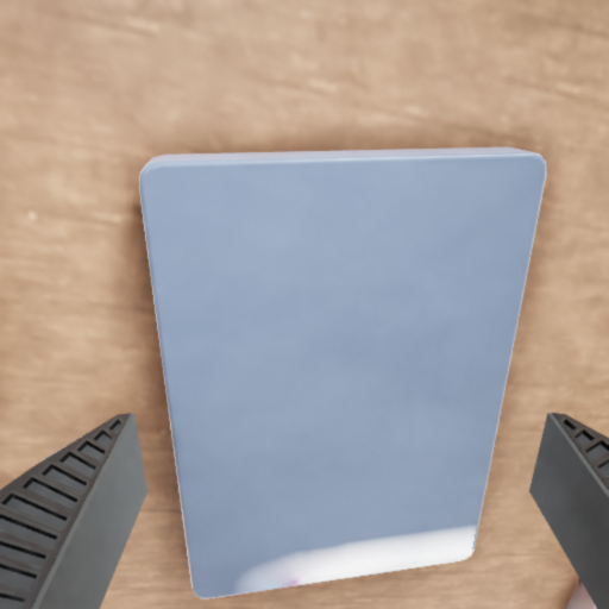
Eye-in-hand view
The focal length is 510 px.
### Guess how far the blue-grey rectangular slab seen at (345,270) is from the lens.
136 millimeters

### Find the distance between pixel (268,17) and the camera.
121 millimeters

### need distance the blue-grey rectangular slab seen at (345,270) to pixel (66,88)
81 millimeters

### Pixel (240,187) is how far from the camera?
122 millimeters

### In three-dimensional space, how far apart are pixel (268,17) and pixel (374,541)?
167 millimeters

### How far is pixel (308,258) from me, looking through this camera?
133 millimeters

